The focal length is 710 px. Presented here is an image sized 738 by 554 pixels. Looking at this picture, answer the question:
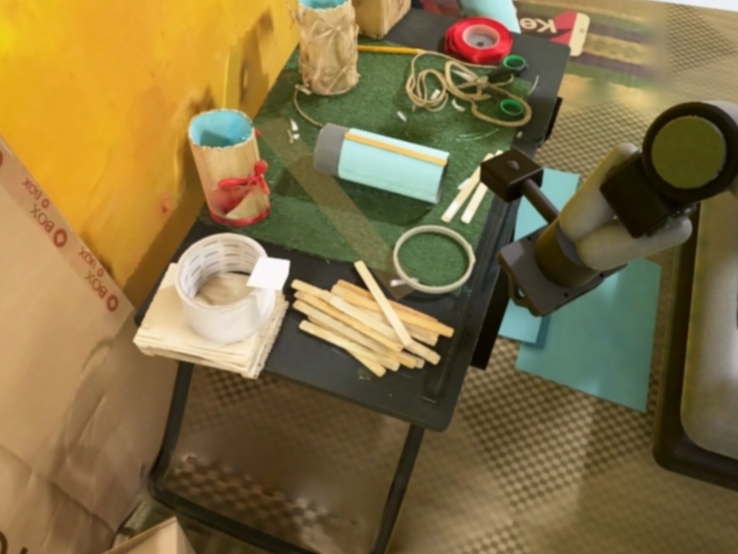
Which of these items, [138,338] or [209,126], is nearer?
[138,338]

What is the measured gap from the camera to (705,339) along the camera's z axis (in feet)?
2.753

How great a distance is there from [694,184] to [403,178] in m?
0.450

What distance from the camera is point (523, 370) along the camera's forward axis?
1.012 meters

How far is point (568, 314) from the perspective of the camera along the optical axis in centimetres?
106.1

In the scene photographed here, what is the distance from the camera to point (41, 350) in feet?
2.408

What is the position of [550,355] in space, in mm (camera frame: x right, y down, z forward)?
(266, 115, 1024)

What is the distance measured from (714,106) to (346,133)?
50.6 cm

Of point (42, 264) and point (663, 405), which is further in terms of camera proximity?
point (663, 405)

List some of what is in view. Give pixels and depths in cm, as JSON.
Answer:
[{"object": "white tape roll", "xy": [246, 312], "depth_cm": 72.7}, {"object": "wooden stick pencil holder", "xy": [232, 152], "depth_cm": 77.9}, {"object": "twine wrapped pencil holder", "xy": [323, 42], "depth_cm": 93.8}, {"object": "translucent beige strip", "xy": [382, 266], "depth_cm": 84.2}]

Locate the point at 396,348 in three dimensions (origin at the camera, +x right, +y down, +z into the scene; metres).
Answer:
(0.030, 0.078, 0.775)

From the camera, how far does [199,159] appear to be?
2.604ft

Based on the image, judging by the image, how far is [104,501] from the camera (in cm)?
86.9

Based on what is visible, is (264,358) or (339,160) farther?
(339,160)

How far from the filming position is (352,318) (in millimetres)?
800

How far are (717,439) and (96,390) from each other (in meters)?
0.707

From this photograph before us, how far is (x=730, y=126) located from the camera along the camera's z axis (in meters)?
0.425

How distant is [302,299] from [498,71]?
464mm
